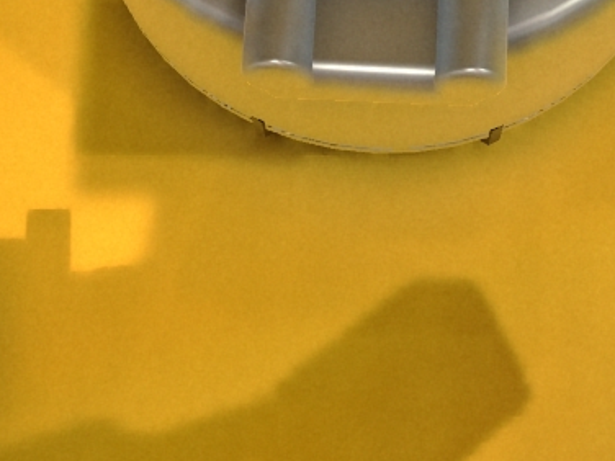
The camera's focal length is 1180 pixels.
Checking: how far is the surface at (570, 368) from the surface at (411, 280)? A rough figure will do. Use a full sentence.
The straight-line distance between the surface at (570, 368) and the surface at (411, 280) is 1 inch.

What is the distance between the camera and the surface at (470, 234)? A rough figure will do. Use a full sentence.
From the lens, the surface at (470, 234) is about 7 inches away.

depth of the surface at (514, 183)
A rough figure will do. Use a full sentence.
The photo places the surface at (514, 183) at a depth of 7 inches.

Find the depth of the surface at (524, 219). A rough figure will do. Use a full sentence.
Looking through the camera, the surface at (524, 219) is about 7 inches away.

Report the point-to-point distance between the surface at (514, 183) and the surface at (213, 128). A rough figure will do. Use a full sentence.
Measured in 3D, the distance from the surface at (514, 183) to the surface at (213, 128) is 2 inches.

